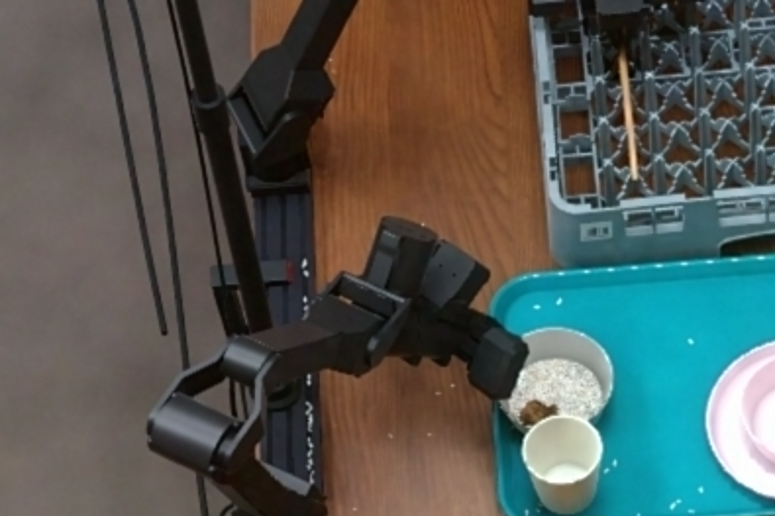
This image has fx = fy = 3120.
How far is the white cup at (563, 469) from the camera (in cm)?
308.8
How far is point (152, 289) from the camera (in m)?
4.108
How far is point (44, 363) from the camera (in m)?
4.060
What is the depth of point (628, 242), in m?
3.196
